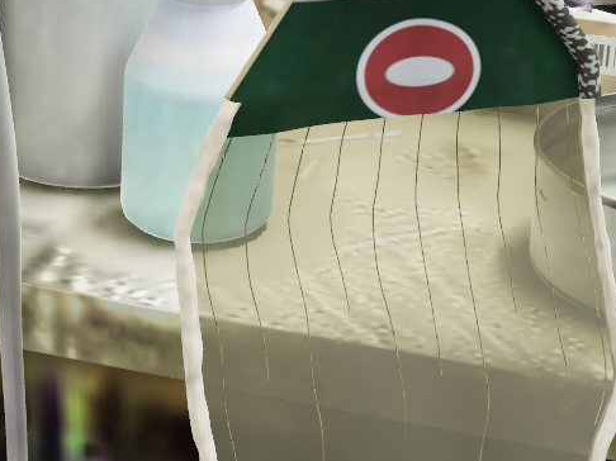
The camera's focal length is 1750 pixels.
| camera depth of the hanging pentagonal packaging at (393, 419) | 38 centimetres |
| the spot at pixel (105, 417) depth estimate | 47 centimetres |
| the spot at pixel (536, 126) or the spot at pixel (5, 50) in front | the spot at pixel (536, 126) |
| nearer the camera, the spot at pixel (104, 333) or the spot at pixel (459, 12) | the spot at pixel (459, 12) |
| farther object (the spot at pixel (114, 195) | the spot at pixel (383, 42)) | the spot at pixel (114, 195) |
